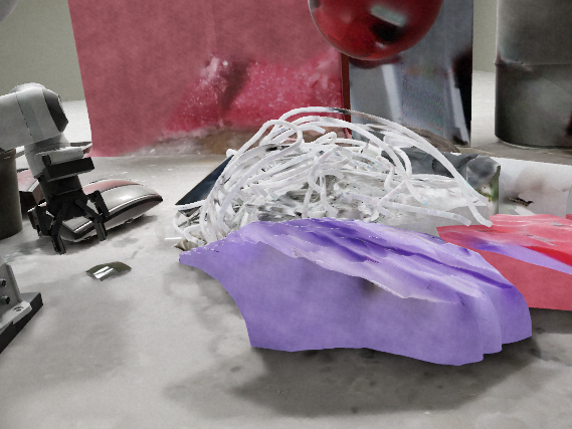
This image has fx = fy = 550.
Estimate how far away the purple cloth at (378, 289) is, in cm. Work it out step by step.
Actual span ≈ 43.2 cm
Endpoints: (211, 275), (525, 302)
Span in pixels = sqrt((525 - 211)^2 + (302 - 275)^2) = 315 px
Depth = focal length * actual span / span in pixels = 550 * 43.2 / 315 = 75.4 cm
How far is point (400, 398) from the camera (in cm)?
66.2
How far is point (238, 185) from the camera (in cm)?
89.0
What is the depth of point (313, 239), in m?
0.782
